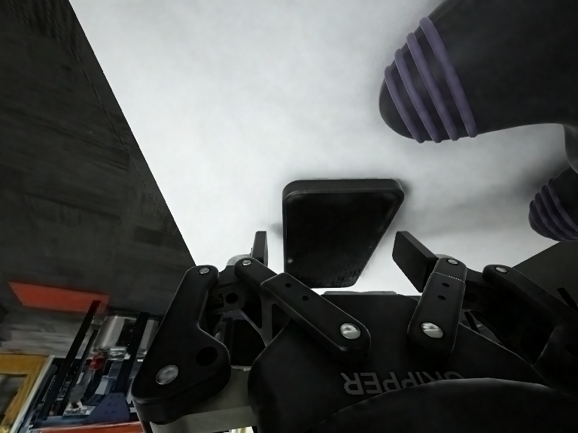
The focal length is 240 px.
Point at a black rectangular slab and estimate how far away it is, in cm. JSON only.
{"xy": [354, 222], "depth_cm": 14.5}
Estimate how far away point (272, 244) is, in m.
0.181
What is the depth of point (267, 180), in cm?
12.8
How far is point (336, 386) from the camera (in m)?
0.061
